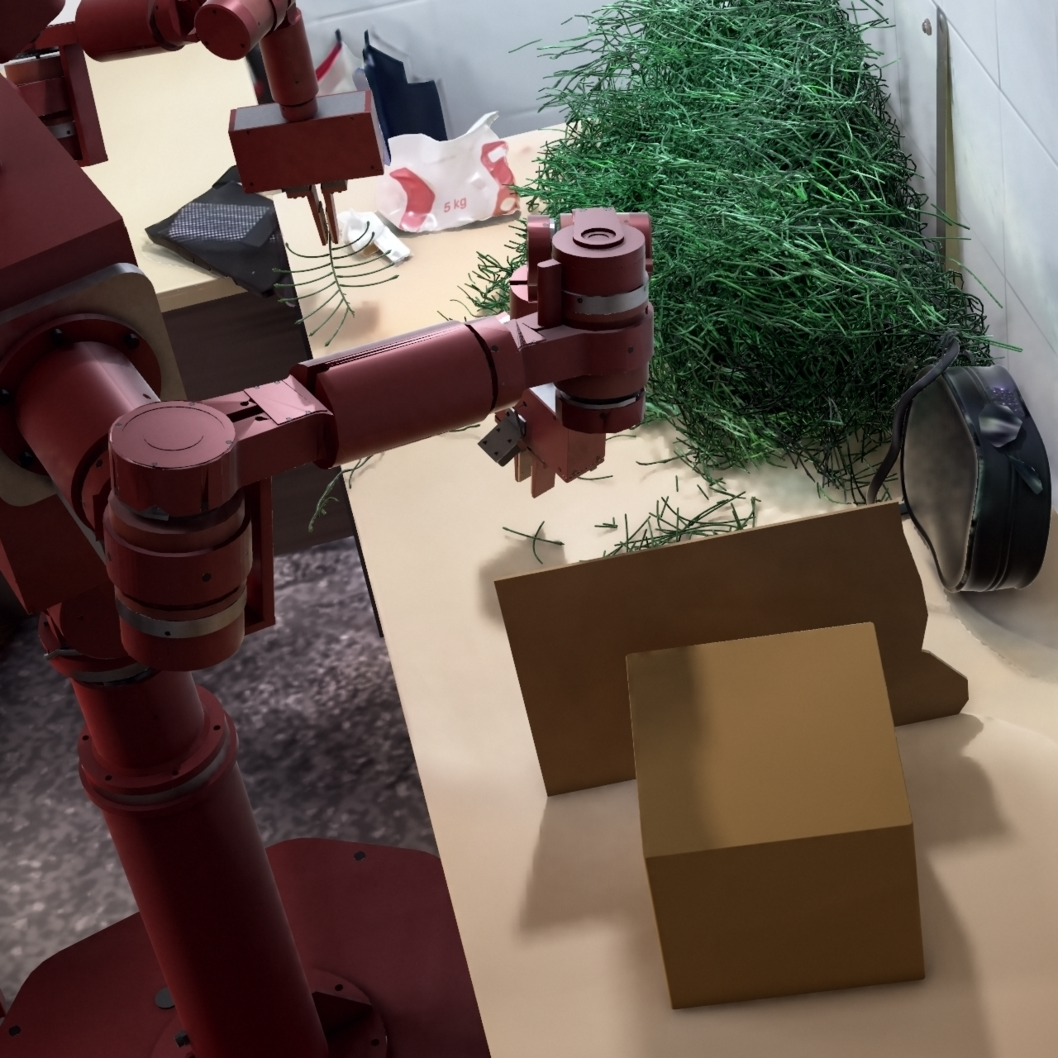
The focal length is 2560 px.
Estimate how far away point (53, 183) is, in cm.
188.7
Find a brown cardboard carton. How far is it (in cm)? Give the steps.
Pixel: (743, 883)
Edge pixels: (753, 637), (796, 995)
Apparent size = √((796 − 753)² + (995 − 637)²) = 361 px
Actual size ≈ 26.8 cm
Depth = focal length × actual size / apparent size = 2560 × 26.8 / 361 = 190.0 cm
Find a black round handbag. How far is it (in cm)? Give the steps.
Pixel: (998, 517)
Edge pixels: (901, 398), (1045, 553)
Apparent size = √((1045 − 901)² + (553 − 398)²) = 212 px
Actual size ≈ 17.8 cm
Depth = focal length × actual size / apparent size = 2560 × 17.8 / 212 = 214.9 cm
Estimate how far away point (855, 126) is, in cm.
240.1
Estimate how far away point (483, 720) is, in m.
2.170
